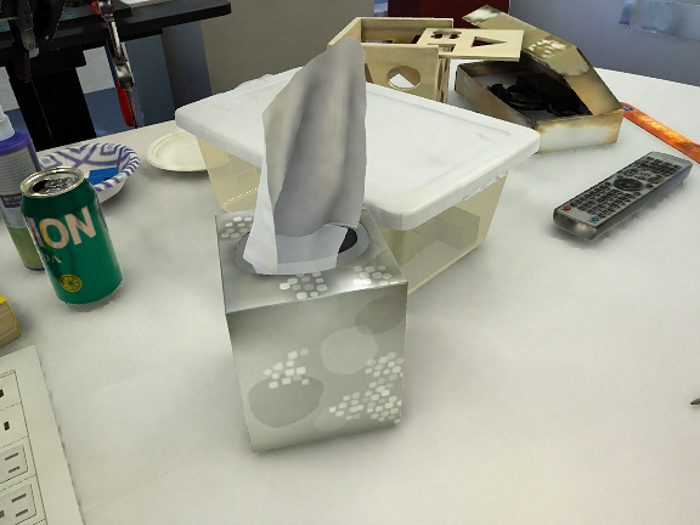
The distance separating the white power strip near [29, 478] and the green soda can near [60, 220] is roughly 20.6 cm.
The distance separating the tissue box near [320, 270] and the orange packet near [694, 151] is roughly 61.6 cm.
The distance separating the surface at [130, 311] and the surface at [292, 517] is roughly 26.3 cm.
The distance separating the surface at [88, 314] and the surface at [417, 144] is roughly 34.5 cm.
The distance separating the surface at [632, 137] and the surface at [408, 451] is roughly 60.2 cm.
